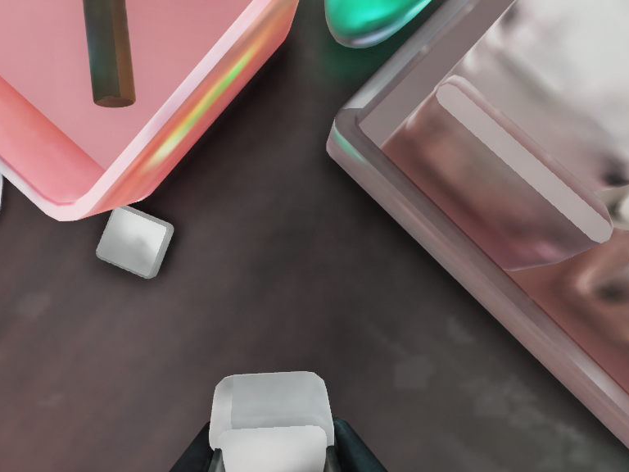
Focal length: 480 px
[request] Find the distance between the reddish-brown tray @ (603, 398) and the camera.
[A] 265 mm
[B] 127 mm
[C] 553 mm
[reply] B
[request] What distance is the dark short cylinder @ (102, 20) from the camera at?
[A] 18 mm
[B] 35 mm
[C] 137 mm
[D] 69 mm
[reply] C
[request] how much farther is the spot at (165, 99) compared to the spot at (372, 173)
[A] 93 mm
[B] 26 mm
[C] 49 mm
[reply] B
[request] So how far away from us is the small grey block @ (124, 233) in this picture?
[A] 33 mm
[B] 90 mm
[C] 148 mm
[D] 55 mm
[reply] C
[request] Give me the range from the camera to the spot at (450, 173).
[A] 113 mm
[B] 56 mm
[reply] A
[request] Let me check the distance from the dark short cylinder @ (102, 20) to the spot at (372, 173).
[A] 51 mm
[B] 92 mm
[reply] B
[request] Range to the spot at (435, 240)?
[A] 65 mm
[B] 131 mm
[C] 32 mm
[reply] B
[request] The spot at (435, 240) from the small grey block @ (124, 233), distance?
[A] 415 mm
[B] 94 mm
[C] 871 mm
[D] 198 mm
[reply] B
